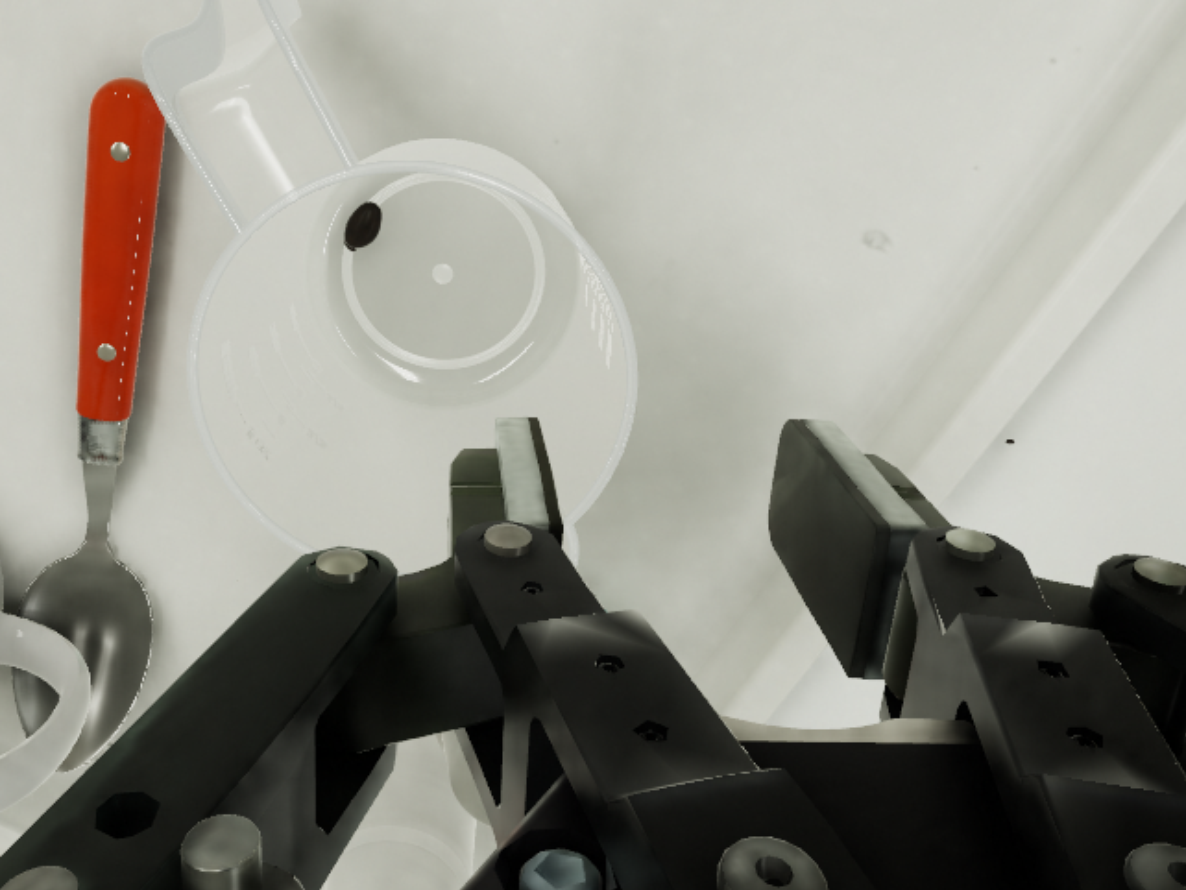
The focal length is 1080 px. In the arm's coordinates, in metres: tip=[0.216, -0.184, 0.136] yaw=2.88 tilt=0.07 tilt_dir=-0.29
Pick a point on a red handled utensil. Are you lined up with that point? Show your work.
Red handled utensil: pixel (87, 588)
Going straight down, the gripper lands at: (605, 288)
Error right in the picture ≈ -0.143 m
Error up in the picture ≈ -0.094 m
Picture right, in the arm's axes = (cos(yaw), sin(yaw)) = (cos(2.88), sin(2.88)) = (-0.966, 0.259)
Picture up, in the arm's axes = (-sin(yaw), cos(yaw)) = (-0.259, -0.966)
Move = error right · picture right + error up · picture up = -0.143 · (-0.966, 0.259) + (-0.094) · (-0.259, -0.966) = (0.162, 0.054) m
New position = tip + move = (0.216, -0.184) + (0.162, 0.054) = (0.378, -0.130) m
Distance to move = √(0.162² + 0.054²) = 0.171 m
Lined up (within 0.02 m)? 0.171 ≥ 0.02, so no
